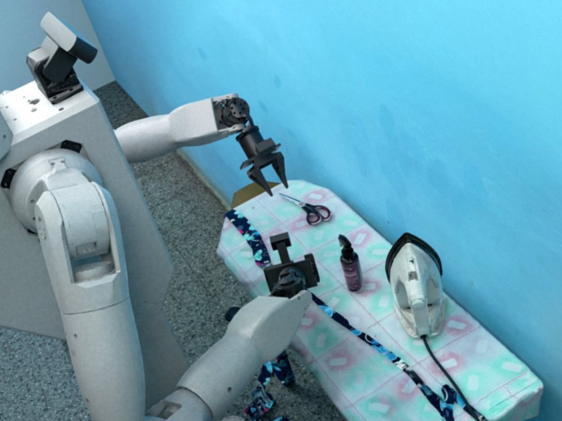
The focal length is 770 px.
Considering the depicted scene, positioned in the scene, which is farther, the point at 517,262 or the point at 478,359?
the point at 478,359

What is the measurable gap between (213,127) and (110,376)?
774 mm

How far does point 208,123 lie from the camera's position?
183.8 cm

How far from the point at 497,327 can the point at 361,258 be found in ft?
1.250

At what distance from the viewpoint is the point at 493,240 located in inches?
59.96

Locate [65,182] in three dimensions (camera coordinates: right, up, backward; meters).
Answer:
(-0.353, 0.046, -1.251)

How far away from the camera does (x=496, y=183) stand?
1406 millimetres

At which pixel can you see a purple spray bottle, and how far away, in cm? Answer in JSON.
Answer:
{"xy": [349, 270], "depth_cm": 178.4}

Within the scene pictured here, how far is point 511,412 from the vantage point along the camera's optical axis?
1.512m

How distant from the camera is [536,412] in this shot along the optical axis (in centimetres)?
157.2

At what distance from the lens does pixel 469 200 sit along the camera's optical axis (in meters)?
1.527

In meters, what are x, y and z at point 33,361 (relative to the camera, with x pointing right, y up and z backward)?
(-1.013, -0.620, -3.129)

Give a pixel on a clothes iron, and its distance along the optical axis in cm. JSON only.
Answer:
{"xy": [420, 309], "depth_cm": 157.2}

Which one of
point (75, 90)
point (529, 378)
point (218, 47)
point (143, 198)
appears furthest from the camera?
point (218, 47)

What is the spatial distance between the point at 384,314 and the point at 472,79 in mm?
652

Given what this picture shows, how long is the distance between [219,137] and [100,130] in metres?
0.563

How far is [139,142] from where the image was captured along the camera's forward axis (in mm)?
1885

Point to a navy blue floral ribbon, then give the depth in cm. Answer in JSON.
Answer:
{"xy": [450, 398], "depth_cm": 154.6}

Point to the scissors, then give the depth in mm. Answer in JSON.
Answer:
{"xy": [310, 210], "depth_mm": 2094}

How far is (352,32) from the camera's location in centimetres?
162.4

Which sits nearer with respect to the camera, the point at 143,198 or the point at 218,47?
the point at 143,198
